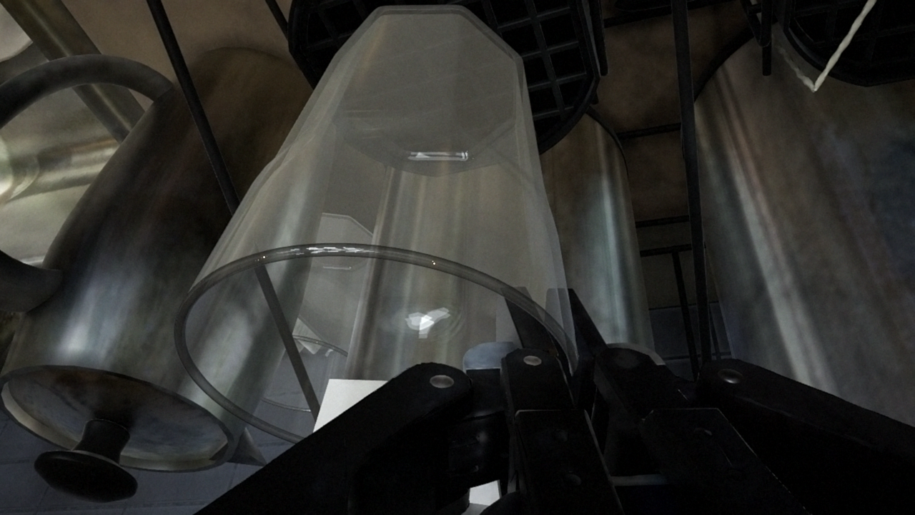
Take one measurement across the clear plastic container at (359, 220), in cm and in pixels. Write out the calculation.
True size ≈ 7.8 cm
Opposite edges: (212, 250), (543, 183)
Size in pixels = sqrt((543 - 212)^2 + (250 - 183)^2) = 338 px
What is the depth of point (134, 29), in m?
0.365
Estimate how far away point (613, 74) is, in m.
0.363
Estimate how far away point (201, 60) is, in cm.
35.6
